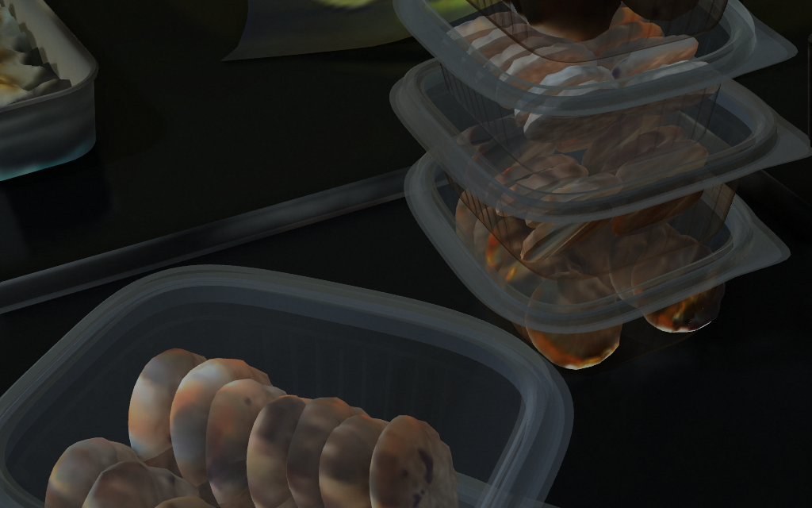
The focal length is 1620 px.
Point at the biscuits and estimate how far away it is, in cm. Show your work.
Position in the image: (704, 316)
Edge pixels: (693, 330), (724, 292)
Size in pixels = √((724 − 693)² + (330 − 292)²) = 49 px
Physical size ≈ 2.2 cm
Distance = focal length × physical size ÷ size in pixels = 1620 × 2.2 ÷ 49 = 72.7 cm
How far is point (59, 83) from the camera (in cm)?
83.9
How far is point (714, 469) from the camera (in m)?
0.625
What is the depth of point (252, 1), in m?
0.953
